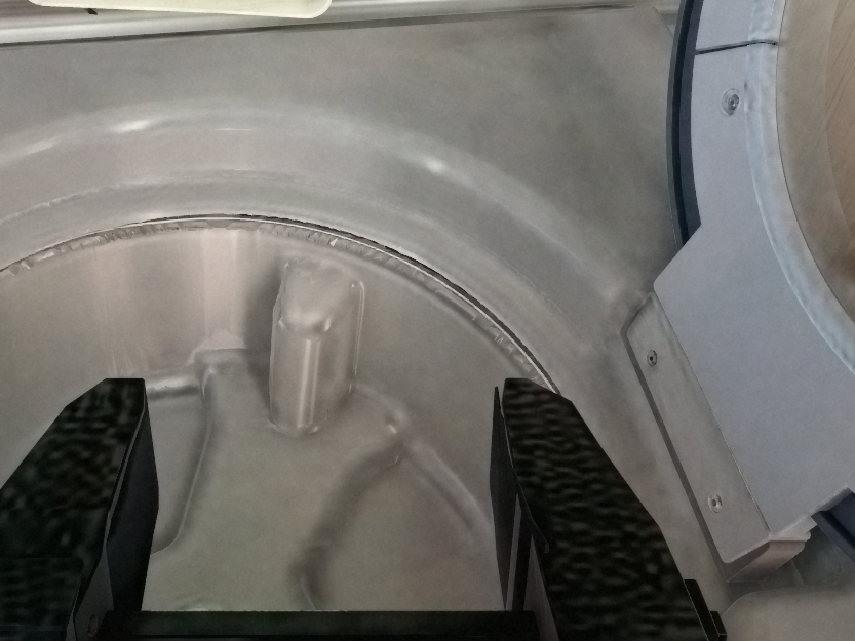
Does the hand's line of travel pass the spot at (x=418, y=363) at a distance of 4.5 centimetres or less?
No.

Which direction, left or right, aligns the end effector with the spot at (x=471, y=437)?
Right.

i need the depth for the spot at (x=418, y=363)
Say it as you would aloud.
Thirty-five centimetres.

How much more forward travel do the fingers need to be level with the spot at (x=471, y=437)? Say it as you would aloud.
Fifteen centimetres.

